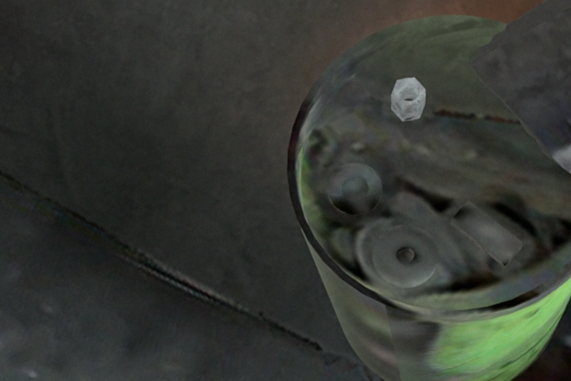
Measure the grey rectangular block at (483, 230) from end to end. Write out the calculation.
Actual span ≈ 5.7 cm
Opposite edges: (458, 211), (515, 255)
Span in the image = √((515 − 458)² + (255 − 211)²) = 72 px
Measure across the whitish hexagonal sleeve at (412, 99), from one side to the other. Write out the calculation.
Actual span ≈ 2.9 cm
Opposite edges: (391, 99), (425, 99)
Span in the image = 425 − 391 = 34 px
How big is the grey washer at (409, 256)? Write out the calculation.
Actual span ≈ 5.2 cm
Opposite edges: (372, 256), (437, 256)
Span in the image = 437 − 372 = 65 px
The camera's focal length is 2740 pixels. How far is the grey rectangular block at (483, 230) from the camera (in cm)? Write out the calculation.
Distance from the camera = focal length × actual span ÷ span in the image = 2740 × 5.7 ÷ 72 = 216.9 cm
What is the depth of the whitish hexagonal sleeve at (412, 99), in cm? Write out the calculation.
Distance from the camera = focal length × actual span ÷ span in the image = 2740 × 2.9 ÷ 34 = 233.7 cm
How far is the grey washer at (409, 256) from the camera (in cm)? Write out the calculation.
Distance from the camera = focal length × actual span ÷ span in the image = 2740 × 5.2 ÷ 65 = 219.2 cm
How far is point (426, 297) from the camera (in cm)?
215.2
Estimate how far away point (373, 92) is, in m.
2.226
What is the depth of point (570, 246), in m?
2.161
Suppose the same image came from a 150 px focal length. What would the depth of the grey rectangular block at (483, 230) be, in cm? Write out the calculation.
Distance from the camera = focal length × actual span ÷ span in the image = 150 × 5.7 ÷ 72 = 11.9 cm
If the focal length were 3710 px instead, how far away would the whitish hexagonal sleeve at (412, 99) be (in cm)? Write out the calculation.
Distance from the camera = focal length × actual span ÷ span in the image = 3710 × 2.9 ÷ 34 = 316.4 cm
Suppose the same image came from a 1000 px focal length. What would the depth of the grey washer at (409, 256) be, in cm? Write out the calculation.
Distance from the camera = focal length × actual span ÷ span in the image = 1000 × 5.2 ÷ 65 = 80.0 cm
